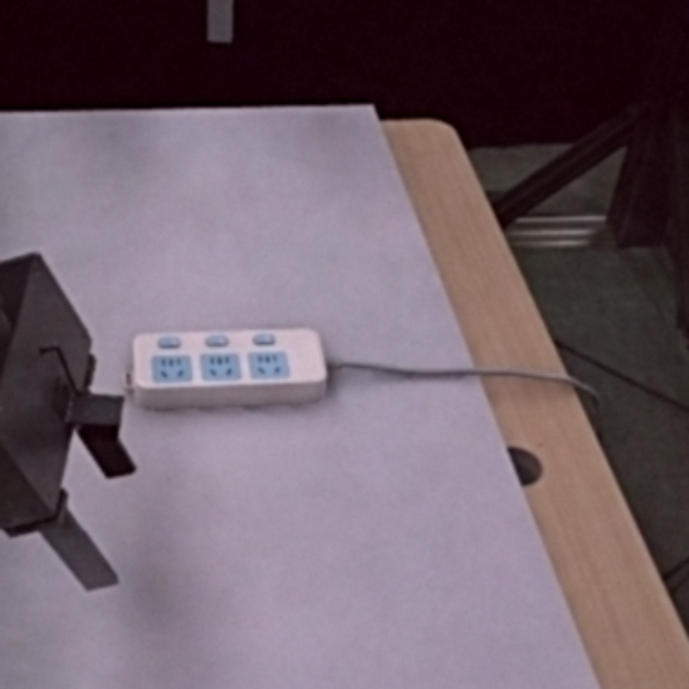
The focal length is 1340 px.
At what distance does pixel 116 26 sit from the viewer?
2313 millimetres

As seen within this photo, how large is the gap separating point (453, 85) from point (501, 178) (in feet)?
0.669

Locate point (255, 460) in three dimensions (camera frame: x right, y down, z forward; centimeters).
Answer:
(-7.4, 9.6, 110.8)

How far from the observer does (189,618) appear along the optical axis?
985 mm

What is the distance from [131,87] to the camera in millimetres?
2398

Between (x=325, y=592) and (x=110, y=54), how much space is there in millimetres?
1552

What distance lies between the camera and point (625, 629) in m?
1.038

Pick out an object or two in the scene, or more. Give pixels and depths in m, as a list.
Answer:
- white power strip [292, 358]: 1.163 m

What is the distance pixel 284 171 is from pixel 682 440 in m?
0.953

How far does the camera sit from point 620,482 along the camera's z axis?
201.0cm

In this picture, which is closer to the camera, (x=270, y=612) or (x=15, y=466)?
(x=15, y=466)

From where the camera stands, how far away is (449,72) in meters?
2.495

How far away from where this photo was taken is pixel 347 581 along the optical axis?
1024mm

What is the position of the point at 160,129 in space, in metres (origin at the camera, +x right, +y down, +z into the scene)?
(-0.200, -0.234, 1.457)

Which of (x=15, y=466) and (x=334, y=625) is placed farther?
(x=334, y=625)

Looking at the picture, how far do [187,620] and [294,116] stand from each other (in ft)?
2.275

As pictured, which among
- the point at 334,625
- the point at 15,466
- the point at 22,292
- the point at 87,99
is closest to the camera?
the point at 15,466

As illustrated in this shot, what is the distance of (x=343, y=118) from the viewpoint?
1508mm
